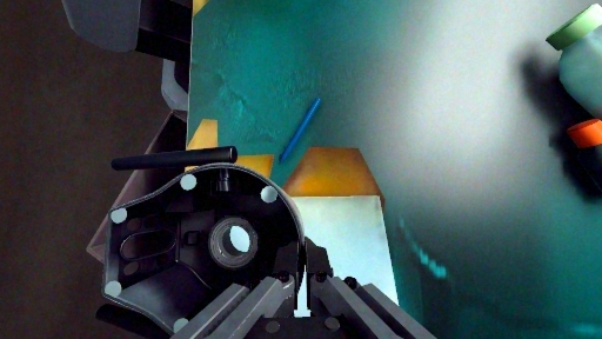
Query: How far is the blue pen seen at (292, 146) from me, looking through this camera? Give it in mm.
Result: 292
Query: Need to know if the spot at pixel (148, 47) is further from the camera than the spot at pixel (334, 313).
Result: Yes.
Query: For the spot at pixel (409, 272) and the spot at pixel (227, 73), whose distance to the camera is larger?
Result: spot at pixel (227, 73)
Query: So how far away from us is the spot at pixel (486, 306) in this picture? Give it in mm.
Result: 259
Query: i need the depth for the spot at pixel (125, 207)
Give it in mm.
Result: 154
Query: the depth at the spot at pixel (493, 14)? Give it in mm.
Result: 291
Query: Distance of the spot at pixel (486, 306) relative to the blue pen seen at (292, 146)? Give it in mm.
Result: 316
